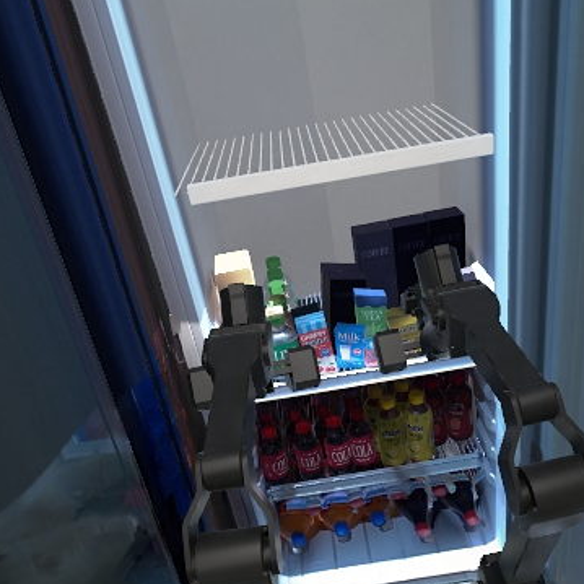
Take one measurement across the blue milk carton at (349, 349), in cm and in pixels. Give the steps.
True span ~ 7.7 cm
Edge pixels: (349, 323), (349, 367)
Span in the image = 367 - 323 = 44 px
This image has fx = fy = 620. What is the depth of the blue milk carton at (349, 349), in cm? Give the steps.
Depth = focal length * true span / span in the image = 620 * 7.7 / 44 = 108.5 cm
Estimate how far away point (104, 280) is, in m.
0.757
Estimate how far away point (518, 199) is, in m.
0.810
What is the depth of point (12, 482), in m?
0.883
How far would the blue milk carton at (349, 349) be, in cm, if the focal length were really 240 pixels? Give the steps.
Depth = focal length * true span / span in the image = 240 * 7.7 / 44 = 42.0 cm
